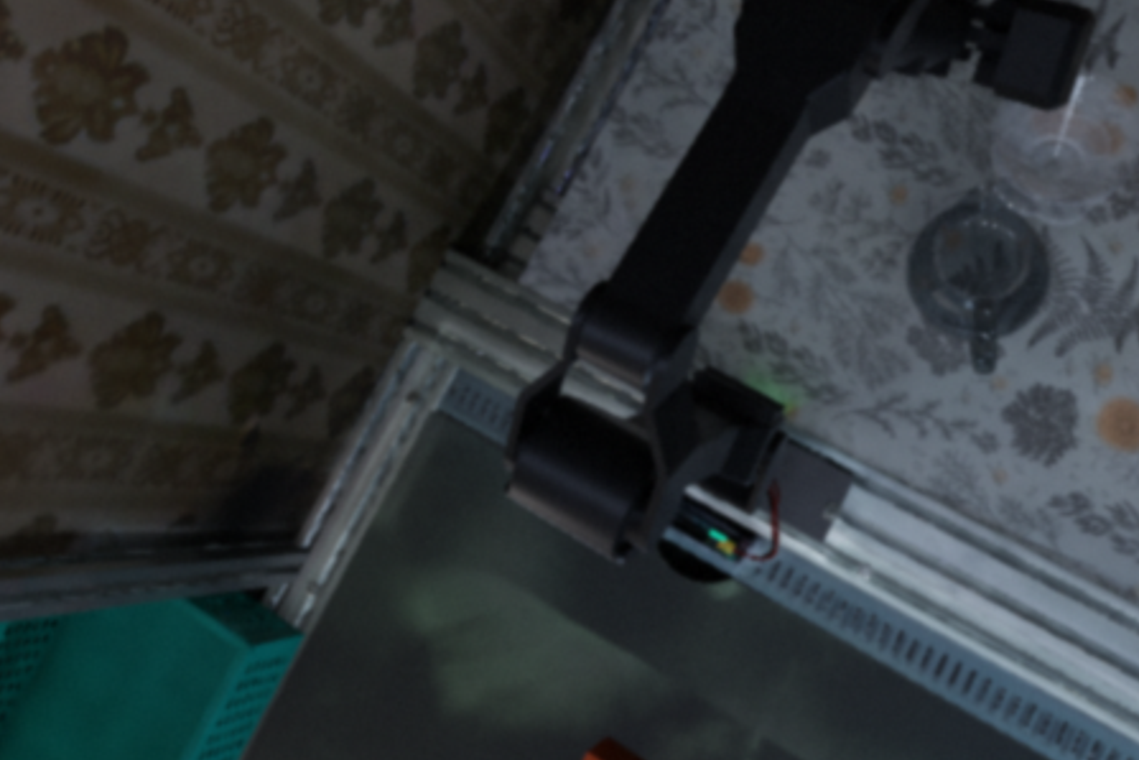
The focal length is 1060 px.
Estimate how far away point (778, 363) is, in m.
0.873
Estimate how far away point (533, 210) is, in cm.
97.0
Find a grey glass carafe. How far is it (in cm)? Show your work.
Pixel: (1005, 271)
Edge pixels: (927, 223), (1028, 323)
Apparent size = sqrt((1028 - 927)^2 + (323 - 223)^2) = 142 px
Actual size: about 10.8 cm
Depth = focal length * actual size / apparent size = 1060 * 10.8 / 142 = 80.6 cm
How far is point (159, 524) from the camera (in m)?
0.758
